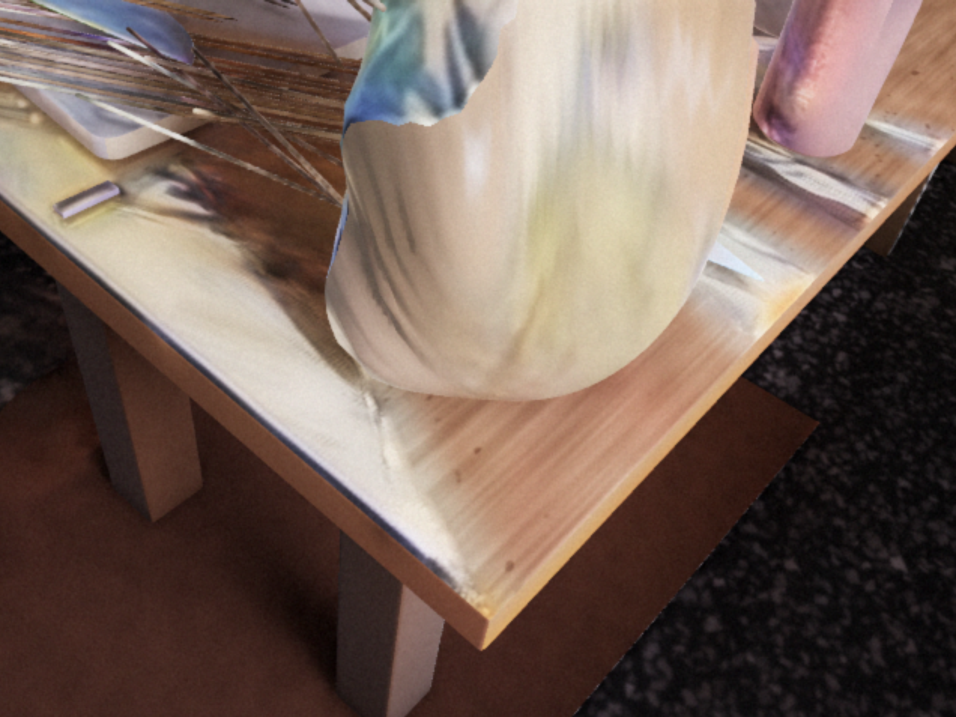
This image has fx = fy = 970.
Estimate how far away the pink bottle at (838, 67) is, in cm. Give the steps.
Physical size ≈ 7.1 cm
Edges: (778, 40), (880, 87)
Size in the image = sqrt((880 - 778)^2 + (87 - 40)^2) = 112 px
Distance from the camera = focal length * physical size / size in the image = 970 * 7.1 / 112 = 61.5 cm
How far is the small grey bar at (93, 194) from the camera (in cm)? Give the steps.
Physical size ≈ 3.2 cm
Edges: (57, 212), (115, 185)
Size in the image = sqrt((115 - 57)^2 + (212 - 185)^2) = 64 px
Distance from the camera = focal length * physical size / size in the image = 970 * 3.2 / 64 = 48.5 cm
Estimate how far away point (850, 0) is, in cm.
57.0
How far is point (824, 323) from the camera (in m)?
1.18
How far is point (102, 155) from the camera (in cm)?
51.8
